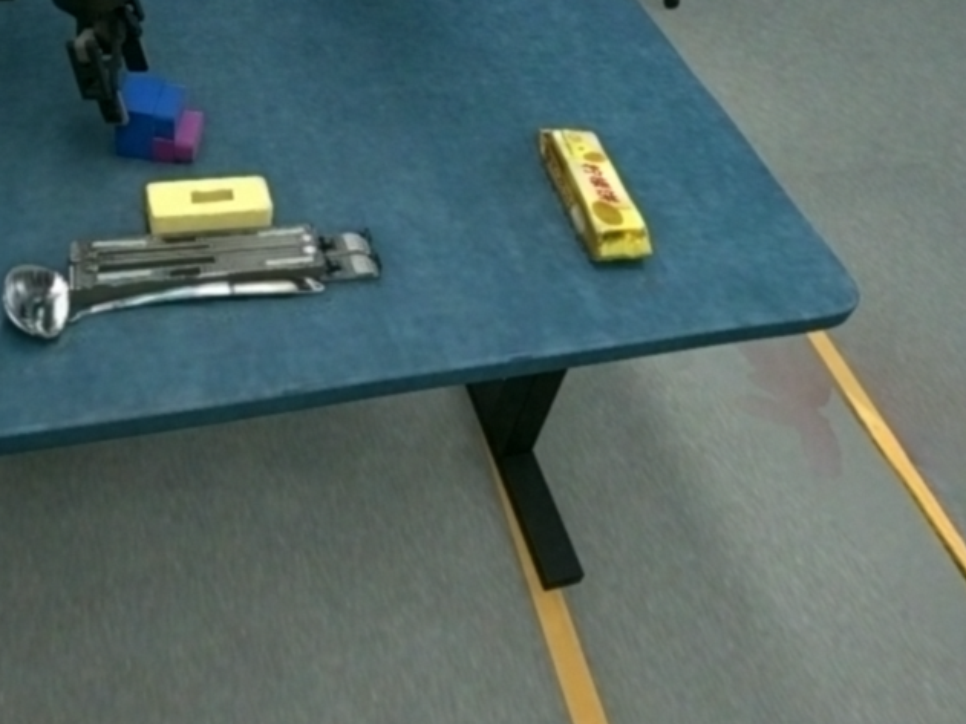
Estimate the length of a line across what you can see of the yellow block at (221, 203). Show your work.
True size ≈ 11.4 cm
Opposite edges: (147, 208), (270, 200)
Size in the image = √((270 − 147)² + (208 − 200)²) = 123 px
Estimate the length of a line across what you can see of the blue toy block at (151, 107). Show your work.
True size ≈ 8.6 cm
Opposite edges: (143, 159), (156, 76)
Size in the image = √((156 − 143)² + (159 − 76)²) = 84 px
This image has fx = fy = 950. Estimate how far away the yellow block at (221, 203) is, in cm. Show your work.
Distance = focal length × true size ÷ size in the image = 950 × 11.4 ÷ 123 = 88.0 cm
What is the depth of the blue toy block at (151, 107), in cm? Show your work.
Distance = focal length × true size ÷ size in the image = 950 × 8.6 ÷ 84 = 97.3 cm
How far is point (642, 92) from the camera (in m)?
1.299
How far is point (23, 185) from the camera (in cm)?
92.1
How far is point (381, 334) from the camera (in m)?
0.889
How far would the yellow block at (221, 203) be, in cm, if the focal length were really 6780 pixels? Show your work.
Distance = focal length × true size ÷ size in the image = 6780 × 11.4 ÷ 123 = 628.4 cm
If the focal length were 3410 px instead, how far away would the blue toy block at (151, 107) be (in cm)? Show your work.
Distance = focal length × true size ÷ size in the image = 3410 × 8.6 ÷ 84 = 349.1 cm
